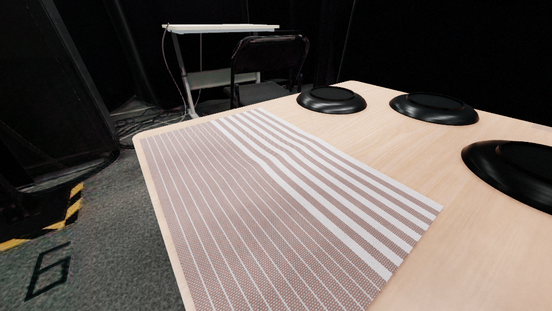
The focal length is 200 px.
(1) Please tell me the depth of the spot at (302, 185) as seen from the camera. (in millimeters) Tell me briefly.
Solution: I'd estimate 296 mm.
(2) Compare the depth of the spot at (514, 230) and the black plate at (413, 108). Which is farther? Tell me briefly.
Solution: The black plate at (413, 108), I'd say.
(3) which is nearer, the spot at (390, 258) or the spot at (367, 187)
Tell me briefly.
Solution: The spot at (390, 258) is in front.
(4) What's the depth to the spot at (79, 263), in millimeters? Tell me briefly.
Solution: It's about 760 mm away.
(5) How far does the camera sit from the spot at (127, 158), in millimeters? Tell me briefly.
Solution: The depth is 1330 mm.
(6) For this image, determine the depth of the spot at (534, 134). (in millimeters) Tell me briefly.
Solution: Roughly 439 mm from the viewpoint.
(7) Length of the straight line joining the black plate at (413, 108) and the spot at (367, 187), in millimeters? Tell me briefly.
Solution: I get 355 mm.
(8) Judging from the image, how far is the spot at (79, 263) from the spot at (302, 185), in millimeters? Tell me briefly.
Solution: ~994 mm
